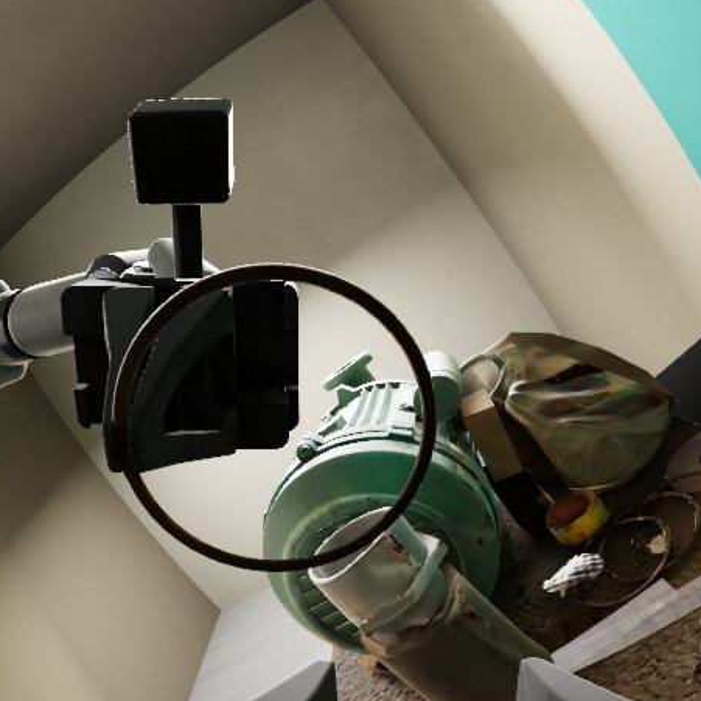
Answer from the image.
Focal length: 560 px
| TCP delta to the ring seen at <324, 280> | Left 0.025 meters, up 0.066 meters, forward 0.076 meters |
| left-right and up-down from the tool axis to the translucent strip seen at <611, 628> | Right 0.145 meters, down 0.168 meters |
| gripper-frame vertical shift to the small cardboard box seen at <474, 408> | Down 0.024 meters |
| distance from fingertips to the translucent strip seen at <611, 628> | 0.354 meters |
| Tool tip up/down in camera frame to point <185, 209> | Up |
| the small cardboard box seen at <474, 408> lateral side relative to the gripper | Right |
